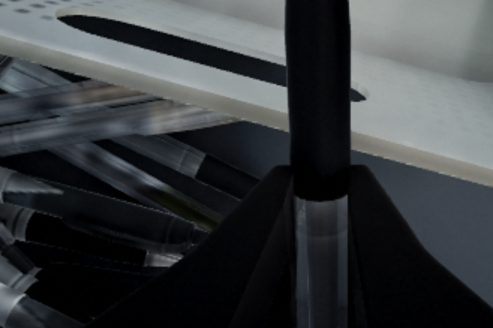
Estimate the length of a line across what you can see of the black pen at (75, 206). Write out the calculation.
Physical size ~ 1.2 cm
Opposite edges: (70, 227), (80, 189)
Size in the image = sqrt((80 - 70)**2 + (227 - 189)**2) = 39 px
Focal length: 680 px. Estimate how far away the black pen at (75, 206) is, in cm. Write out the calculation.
Distance = focal length * physical size / size in the image = 680 * 1.2 / 39 = 20.9 cm
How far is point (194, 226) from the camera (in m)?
0.21
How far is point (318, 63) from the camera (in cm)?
9.1
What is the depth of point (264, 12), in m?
0.20
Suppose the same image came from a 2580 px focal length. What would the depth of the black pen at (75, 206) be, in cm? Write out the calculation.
Distance = focal length * physical size / size in the image = 2580 * 1.2 / 39 = 79.4 cm
